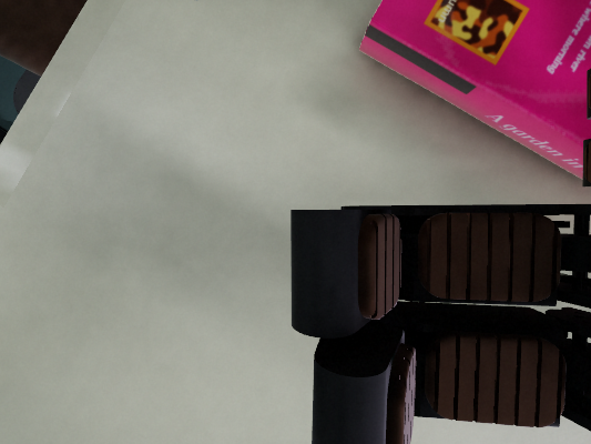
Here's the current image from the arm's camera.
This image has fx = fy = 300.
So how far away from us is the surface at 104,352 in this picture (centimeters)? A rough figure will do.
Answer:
19 centimetres
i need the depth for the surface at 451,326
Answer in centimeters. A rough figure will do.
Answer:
6 centimetres
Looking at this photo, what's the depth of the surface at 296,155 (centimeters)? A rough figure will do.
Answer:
18 centimetres
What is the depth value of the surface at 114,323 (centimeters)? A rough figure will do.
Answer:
19 centimetres
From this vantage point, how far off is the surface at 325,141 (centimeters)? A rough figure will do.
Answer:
18 centimetres
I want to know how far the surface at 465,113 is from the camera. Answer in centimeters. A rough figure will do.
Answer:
18 centimetres
